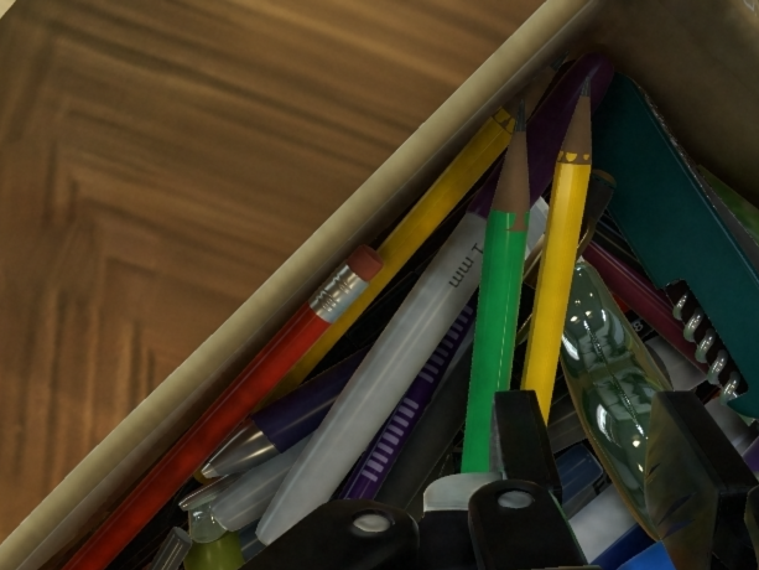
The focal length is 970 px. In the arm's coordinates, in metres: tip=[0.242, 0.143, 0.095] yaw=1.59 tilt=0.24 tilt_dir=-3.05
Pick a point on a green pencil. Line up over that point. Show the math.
Green pencil: pixel (502, 269)
Spot straight below the gripper: (545, 385)
Gap right in the picture ≈ -0.012 m
Gap up in the picture ≈ 0.028 m
Picture right, in the arm's axes = (cos(yaw), sin(yaw)) = (cos(1.59), sin(1.59)) = (-0.019, 1.000)
Picture up, in the arm's axes = (-sin(yaw), cos(yaw)) = (-1.000, -0.019)
Move = gap right × picture right + gap up × picture up = -0.012 × (-0.019, 1.000) + 0.028 × (-1.000, -0.019) = (-0.028, -0.013) m
Target = tip + move = (0.242, 0.143) + (-0.028, -0.013) = (0.214, 0.130) m
Distance to move = √((-0.028)² + (-0.013)²) = 0.031 m
Already lined up (within 0.02 m)? 0.031 ≥ 0.02, so no
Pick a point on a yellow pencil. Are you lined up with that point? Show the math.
Yellow pencil: pixel (559, 258)
Spot straight below the gripper: (545, 385)
Gap right in the picture ≈ 0.000 m
Gap up in the picture ≈ 0.031 m
Picture right, in the arm's axes = (cos(yaw), sin(yaw)) = (cos(1.59), sin(1.59)) = (-0.019, 1.000)
Picture up, in the arm's axes = (-sin(yaw), cos(yaw)) = (-1.000, -0.019)
Move = gap right × picture right + gap up × picture up = 0.000 × (-0.019, 1.000) + 0.031 × (-1.000, -0.019) = (-0.031, -0.001) m
Target = tip + move = (0.242, 0.143) + (-0.031, -0.001) = (0.211, 0.142) m
Distance to move = √((-0.031)² + (-0.001)²) = 0.031 m
Lined up (within 0.02 m)? 0.031 ≥ 0.02, so no
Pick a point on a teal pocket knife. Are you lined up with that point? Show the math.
Teal pocket knife: pixel (677, 226)
Spot straight below the gripper: (545, 385)
Gap right in the picture ≈ 0.029 m
Gap up in the picture ≈ 0.038 m
Picture right, in the arm's axes = (cos(yaw), sin(yaw)) = (cos(1.59), sin(1.59)) = (-0.019, 1.000)
Picture up, in the arm's axes = (-sin(yaw), cos(yaw)) = (-1.000, -0.019)
Move = gap right × picture right + gap up × picture up = 0.029 × (-0.019, 1.000) + 0.038 × (-1.000, -0.019) = (-0.039, 0.028) m
Target = tip + move = (0.242, 0.143) + (-0.039, 0.028) = (0.203, 0.171) m
Distance to move = √((-0.039)² + 0.028²) = 0.048 m
Lined up (within 0.02 m)? 0.048 ≥ 0.02, so no
